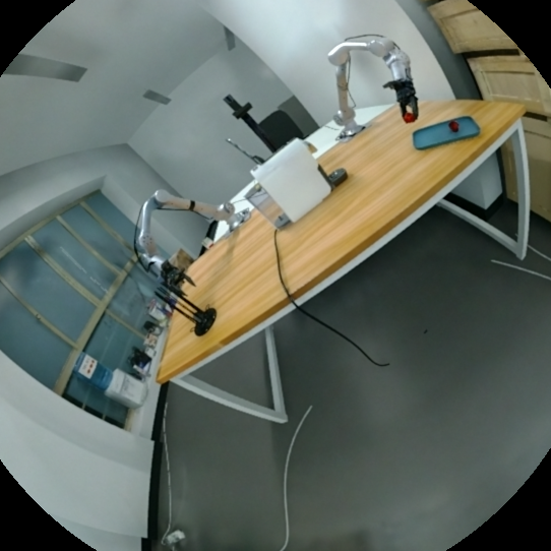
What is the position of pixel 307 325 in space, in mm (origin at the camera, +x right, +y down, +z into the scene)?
(208, 328, 1456)

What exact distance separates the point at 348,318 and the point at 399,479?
913mm

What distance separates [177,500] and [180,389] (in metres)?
1.093

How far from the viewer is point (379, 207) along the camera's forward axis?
0.504m

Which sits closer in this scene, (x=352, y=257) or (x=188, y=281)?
(x=352, y=257)

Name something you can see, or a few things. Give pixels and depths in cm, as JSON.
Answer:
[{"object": "black capsule holder", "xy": [207, 322], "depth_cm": 69.3}, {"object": "blue tray", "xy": [420, 139], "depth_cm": 55.1}, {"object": "water tank", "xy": [258, 200], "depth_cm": 70.7}, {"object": "white coffee machine", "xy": [294, 161], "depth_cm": 64.5}]

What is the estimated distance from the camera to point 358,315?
4.068ft

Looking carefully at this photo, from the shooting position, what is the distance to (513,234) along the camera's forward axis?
741 millimetres

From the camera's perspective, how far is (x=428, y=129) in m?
0.549

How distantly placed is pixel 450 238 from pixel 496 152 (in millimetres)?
595

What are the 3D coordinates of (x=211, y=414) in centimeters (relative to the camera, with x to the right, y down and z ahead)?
(-46.6, 103.7, 144.4)

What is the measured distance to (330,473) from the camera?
0.734 meters

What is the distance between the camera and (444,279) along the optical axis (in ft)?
3.190

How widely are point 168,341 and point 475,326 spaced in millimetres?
1331

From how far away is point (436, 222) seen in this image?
1205 mm

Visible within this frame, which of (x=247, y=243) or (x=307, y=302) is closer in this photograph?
(x=247, y=243)

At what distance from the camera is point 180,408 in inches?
67.56

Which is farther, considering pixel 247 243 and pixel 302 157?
pixel 247 243
